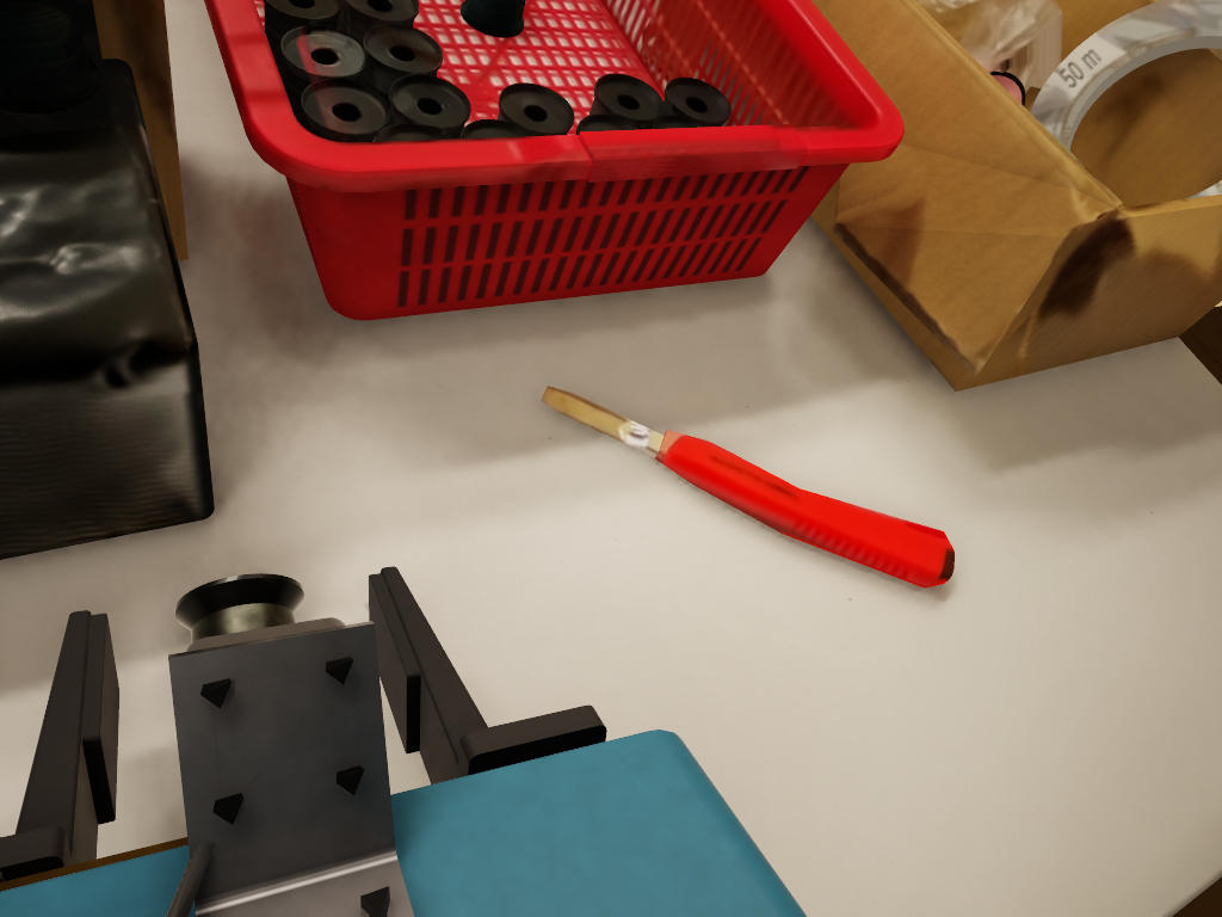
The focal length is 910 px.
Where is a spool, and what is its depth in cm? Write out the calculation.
Position in the image: (550, 121)
Endpoints: (501, 93), (571, 127)
Span in pixels = sqrt((571 - 501)**2 + (127 - 93)**2) = 78 px
True span ~ 3.0 cm
Depth = focal length * true span / span in pixels = 910 * 3.0 / 78 = 35.0 cm
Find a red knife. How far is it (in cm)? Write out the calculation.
Position in the image: (740, 482)
Endpoints: (592, 428), (954, 568)
Span in pixels = sqrt((954 - 592)**2 + (568 - 428)**2) = 388 px
True span ~ 13.6 cm
Depth = focal length * true span / span in pixels = 910 * 13.6 / 388 = 31.9 cm
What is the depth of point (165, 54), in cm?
24.7
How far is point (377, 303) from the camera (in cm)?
30.8
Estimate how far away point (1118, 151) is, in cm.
46.5
